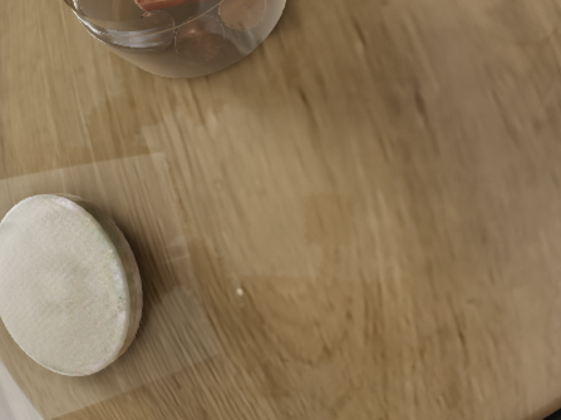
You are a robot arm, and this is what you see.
- Say the depth of the surface at [382, 334]. In inches, please.
- 6.2 inches
- What's the z-distance of the surface at [279, 256] from the camera (inches)?
- 6.3 inches
- What's the camera depth reading for the surface at [547, 277] (inches)?
- 5.8 inches
